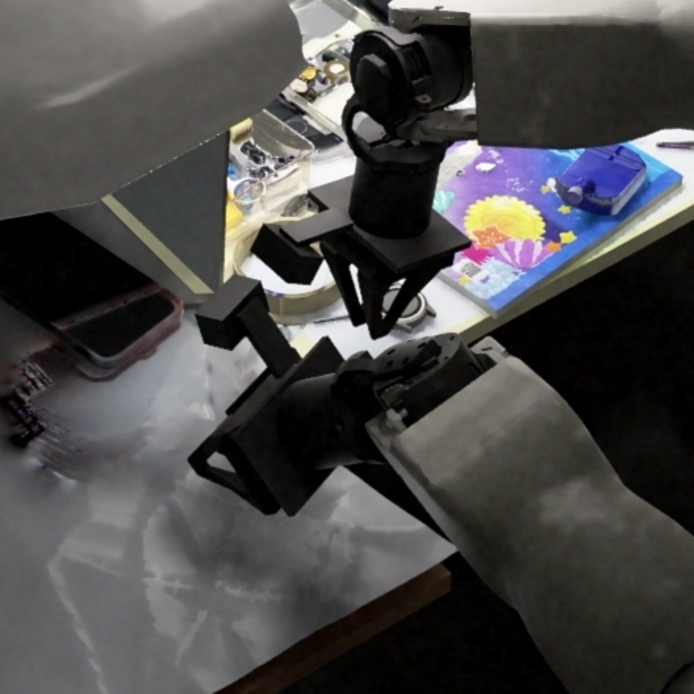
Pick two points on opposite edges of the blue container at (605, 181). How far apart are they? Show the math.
True size ≈ 5.2 cm
Endpoints: (577, 157), (628, 201)
Size in pixels = √((628 − 577)² + (201 − 157)²) = 67 px
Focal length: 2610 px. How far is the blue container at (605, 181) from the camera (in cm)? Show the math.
Distance = focal length × true size ÷ size in pixels = 2610 × 5.2 ÷ 67 = 202.6 cm
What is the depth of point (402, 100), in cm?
169.6
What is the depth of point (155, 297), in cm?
187.7
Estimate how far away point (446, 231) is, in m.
1.792
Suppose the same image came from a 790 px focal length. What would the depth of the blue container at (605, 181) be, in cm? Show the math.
Distance = focal length × true size ÷ size in pixels = 790 × 5.2 ÷ 67 = 61.3 cm
